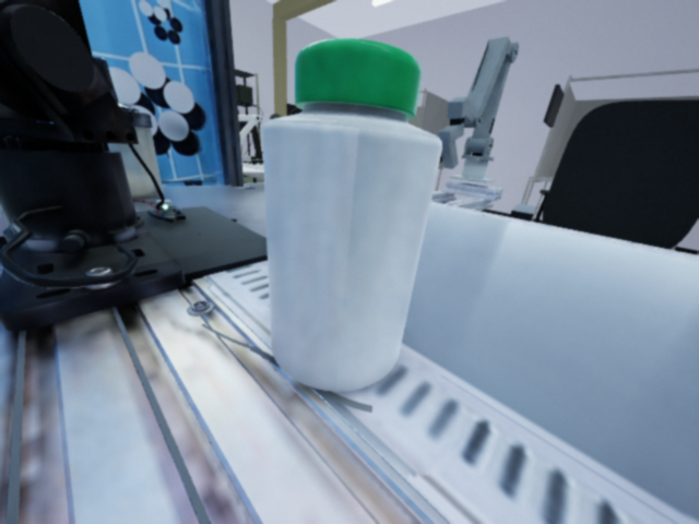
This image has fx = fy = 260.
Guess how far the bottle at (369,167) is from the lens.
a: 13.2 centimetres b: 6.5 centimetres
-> b
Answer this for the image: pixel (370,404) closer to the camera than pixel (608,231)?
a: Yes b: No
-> a
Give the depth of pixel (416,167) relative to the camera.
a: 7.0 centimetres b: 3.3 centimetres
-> a
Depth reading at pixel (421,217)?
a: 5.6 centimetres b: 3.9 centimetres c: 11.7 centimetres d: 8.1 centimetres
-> d
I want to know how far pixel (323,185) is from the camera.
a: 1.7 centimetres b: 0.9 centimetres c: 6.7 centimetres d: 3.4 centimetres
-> c
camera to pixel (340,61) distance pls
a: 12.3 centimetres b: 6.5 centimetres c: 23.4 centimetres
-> b
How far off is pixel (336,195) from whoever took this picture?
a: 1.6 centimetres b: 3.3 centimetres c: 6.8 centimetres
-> c
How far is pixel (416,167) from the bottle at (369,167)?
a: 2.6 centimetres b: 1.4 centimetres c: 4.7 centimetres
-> b
